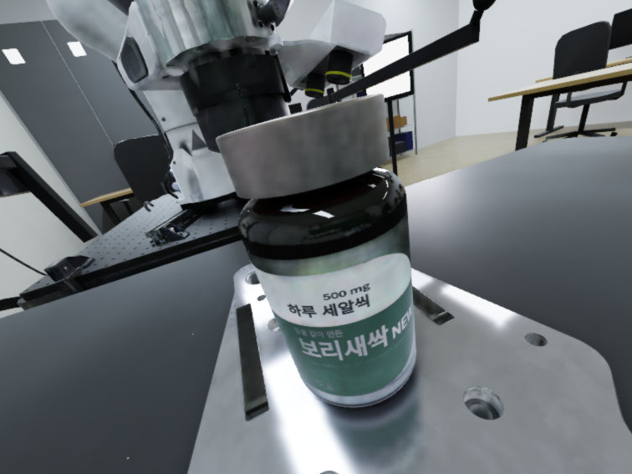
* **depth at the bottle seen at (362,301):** 7.8 centimeters
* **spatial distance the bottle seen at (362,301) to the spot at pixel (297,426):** 7.2 centimeters
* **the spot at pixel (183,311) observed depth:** 25.5 centimeters
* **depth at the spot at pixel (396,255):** 8.0 centimeters
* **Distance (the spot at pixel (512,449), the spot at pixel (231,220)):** 52.8 centimeters
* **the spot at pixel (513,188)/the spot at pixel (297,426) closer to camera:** the spot at pixel (297,426)
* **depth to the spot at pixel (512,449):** 7.7 centimeters
